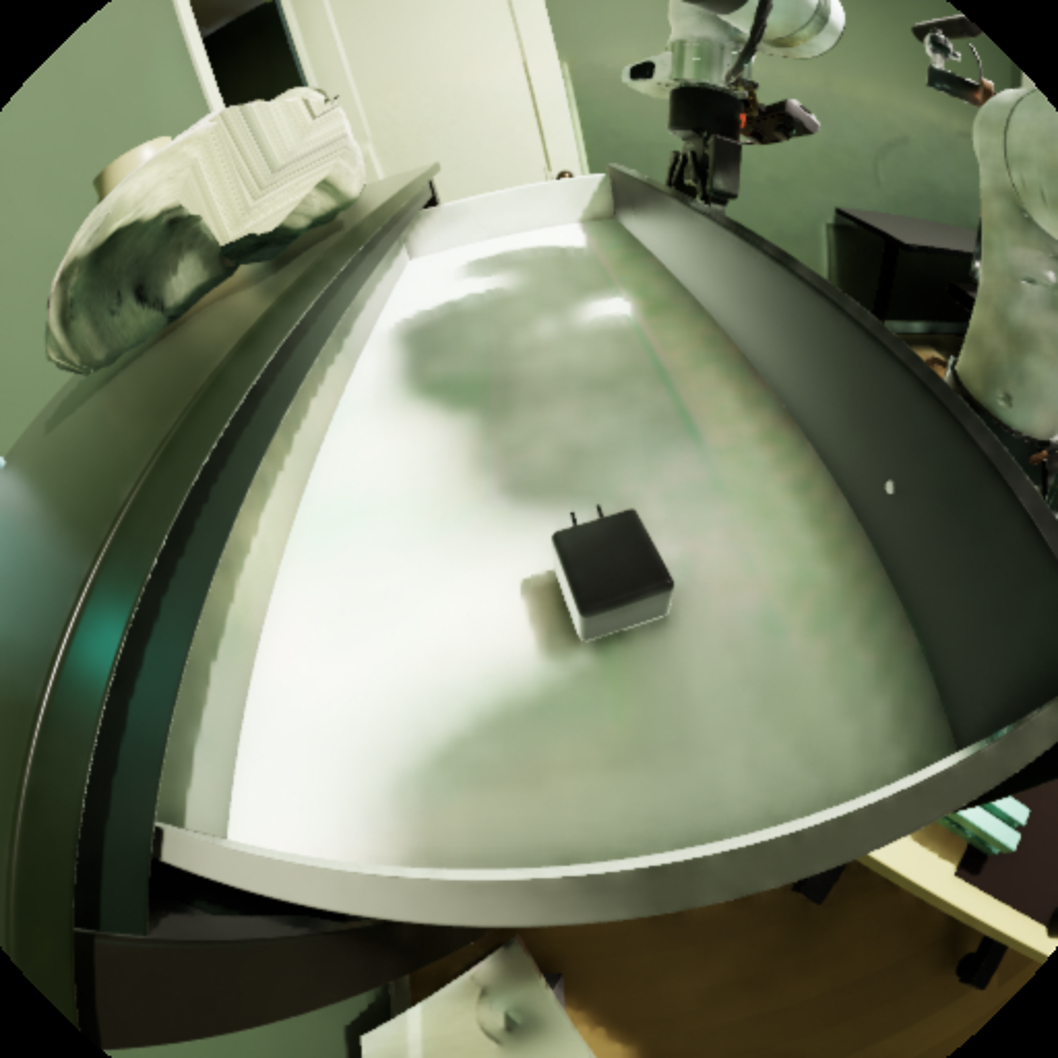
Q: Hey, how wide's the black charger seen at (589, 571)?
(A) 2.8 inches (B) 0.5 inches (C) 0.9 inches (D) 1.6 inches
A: D
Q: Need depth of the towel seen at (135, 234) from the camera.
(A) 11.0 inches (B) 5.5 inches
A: B
